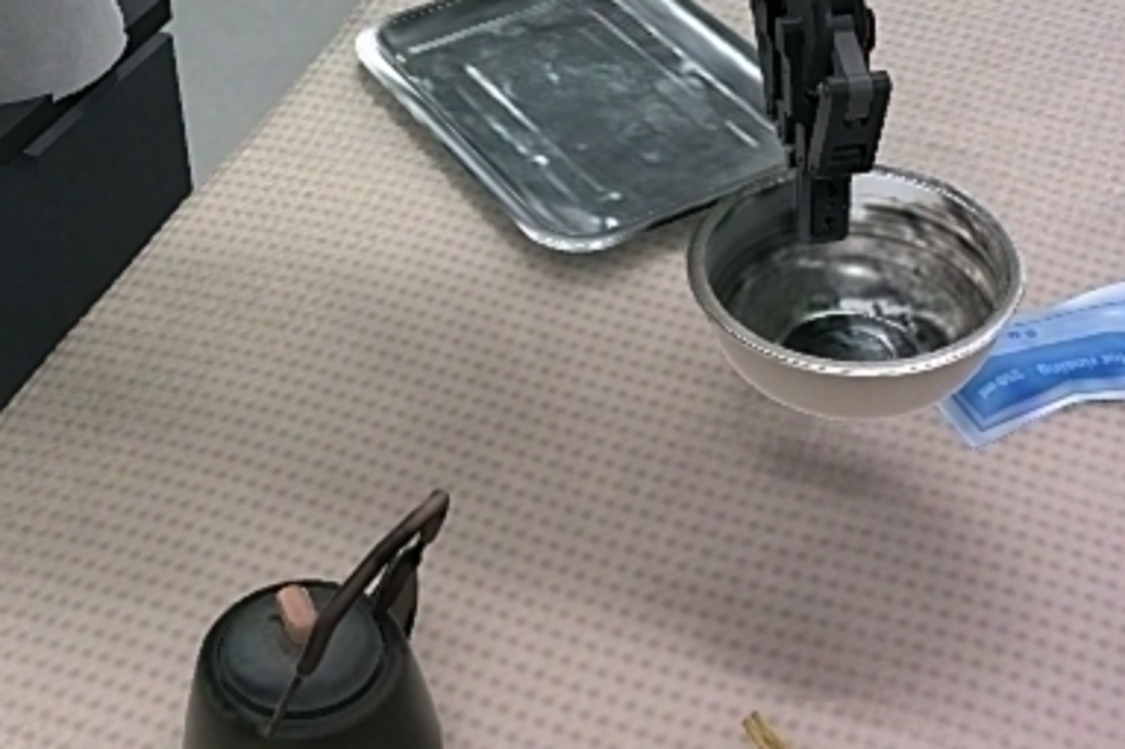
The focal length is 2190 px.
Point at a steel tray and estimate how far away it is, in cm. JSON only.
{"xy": [600, 80], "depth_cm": 125.7}
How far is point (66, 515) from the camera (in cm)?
99.8
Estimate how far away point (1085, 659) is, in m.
0.887
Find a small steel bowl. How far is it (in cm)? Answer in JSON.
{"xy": [926, 312], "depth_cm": 94.2}
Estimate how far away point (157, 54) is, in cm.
132.9
